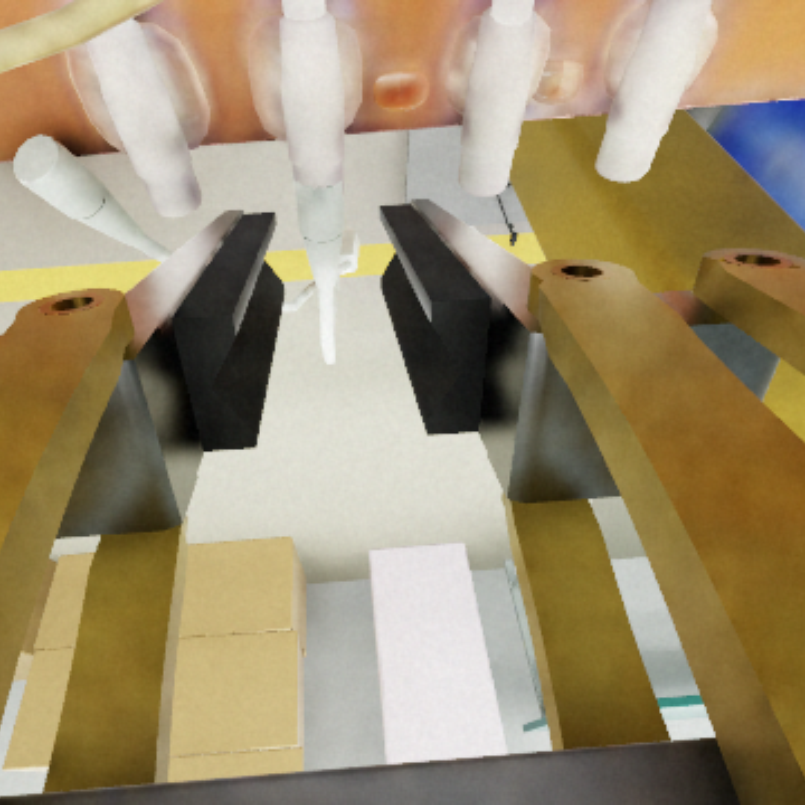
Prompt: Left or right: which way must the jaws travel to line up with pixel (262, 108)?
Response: Left.

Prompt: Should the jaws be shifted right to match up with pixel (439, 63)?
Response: Yes.

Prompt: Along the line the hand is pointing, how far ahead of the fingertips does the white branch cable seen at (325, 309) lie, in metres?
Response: About 0.027 metres.

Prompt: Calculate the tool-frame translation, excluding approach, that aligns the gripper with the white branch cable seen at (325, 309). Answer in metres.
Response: Left 0.002 metres and down 0.025 metres.

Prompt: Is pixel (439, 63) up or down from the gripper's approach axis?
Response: Up.

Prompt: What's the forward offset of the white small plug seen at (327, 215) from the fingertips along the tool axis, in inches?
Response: About 0.3 inches.

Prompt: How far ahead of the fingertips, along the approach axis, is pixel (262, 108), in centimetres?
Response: About 0.7 centimetres.

